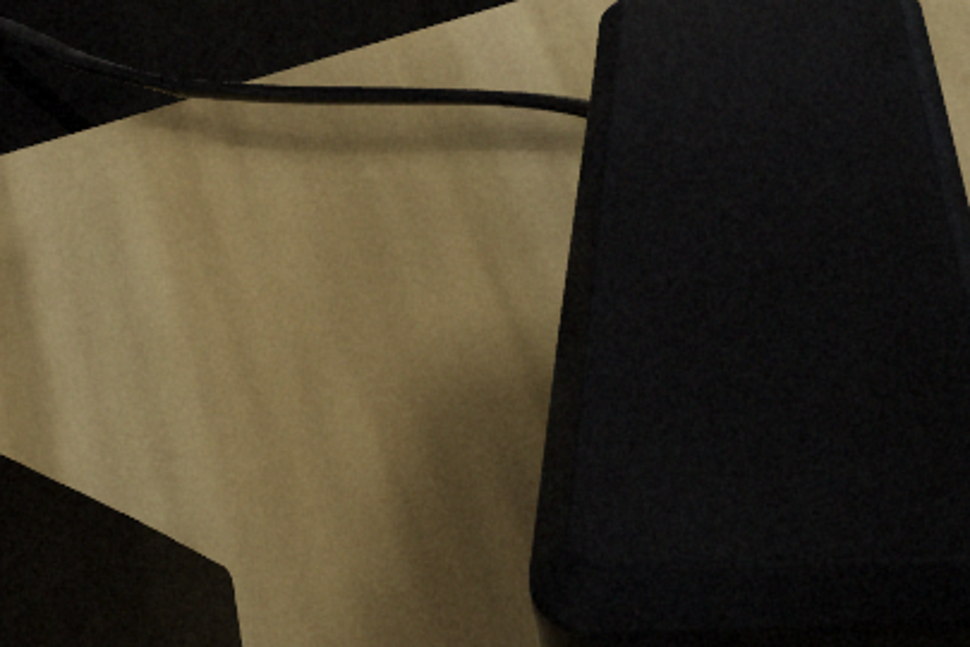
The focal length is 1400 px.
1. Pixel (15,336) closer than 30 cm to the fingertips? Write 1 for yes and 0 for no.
1
